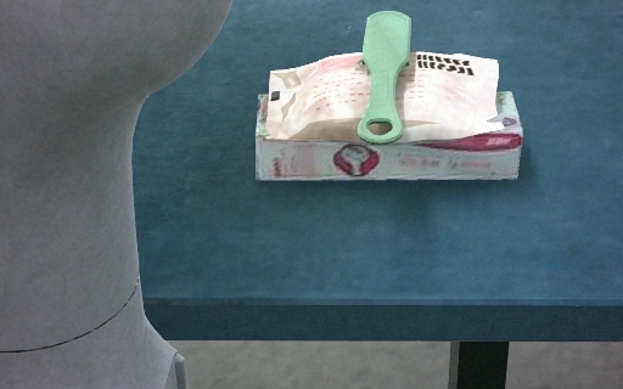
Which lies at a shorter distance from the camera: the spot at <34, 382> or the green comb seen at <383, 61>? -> the spot at <34, 382>
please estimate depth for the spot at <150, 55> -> 0.500 m
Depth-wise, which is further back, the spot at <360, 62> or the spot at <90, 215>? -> the spot at <360, 62>
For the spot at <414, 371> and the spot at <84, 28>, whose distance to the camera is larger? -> the spot at <414, 371>
